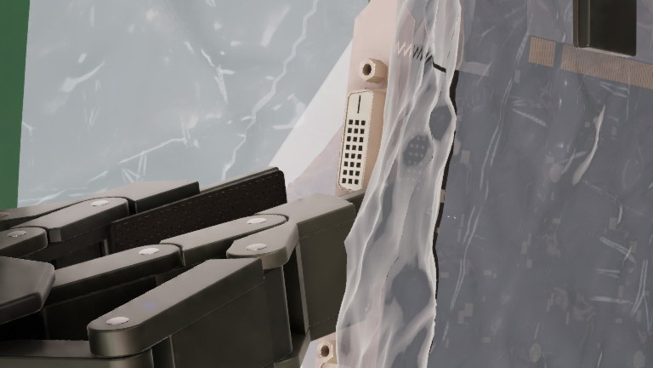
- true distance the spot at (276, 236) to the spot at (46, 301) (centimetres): 4.9
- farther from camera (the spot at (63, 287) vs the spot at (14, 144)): spot at (14, 144)
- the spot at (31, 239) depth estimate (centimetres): 46.3
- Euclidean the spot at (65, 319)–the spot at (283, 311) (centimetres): 4.2
